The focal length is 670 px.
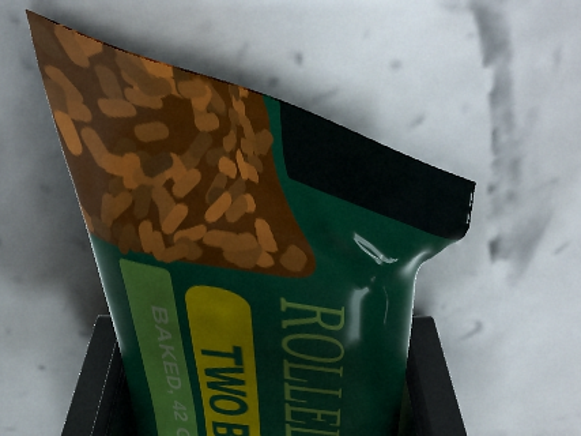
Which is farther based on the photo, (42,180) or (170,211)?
(42,180)

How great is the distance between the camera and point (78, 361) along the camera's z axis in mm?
127

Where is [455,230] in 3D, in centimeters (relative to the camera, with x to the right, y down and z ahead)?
(1.9, 0.1, 7.7)

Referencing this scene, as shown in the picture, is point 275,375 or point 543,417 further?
point 543,417

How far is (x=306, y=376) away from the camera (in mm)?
96

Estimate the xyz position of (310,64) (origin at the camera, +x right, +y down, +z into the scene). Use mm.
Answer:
(3, -21, 93)

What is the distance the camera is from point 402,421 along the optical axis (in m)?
0.110

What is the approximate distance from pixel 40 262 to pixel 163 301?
0.118ft

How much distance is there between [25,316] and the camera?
0.120 meters

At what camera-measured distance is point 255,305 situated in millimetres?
88

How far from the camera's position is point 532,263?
11.4 centimetres

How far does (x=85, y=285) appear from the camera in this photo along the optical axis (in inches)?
4.56

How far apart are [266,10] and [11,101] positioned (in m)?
0.039

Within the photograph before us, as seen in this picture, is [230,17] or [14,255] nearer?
[230,17]

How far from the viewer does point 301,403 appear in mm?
100

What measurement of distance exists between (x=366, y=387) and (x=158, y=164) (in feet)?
0.145

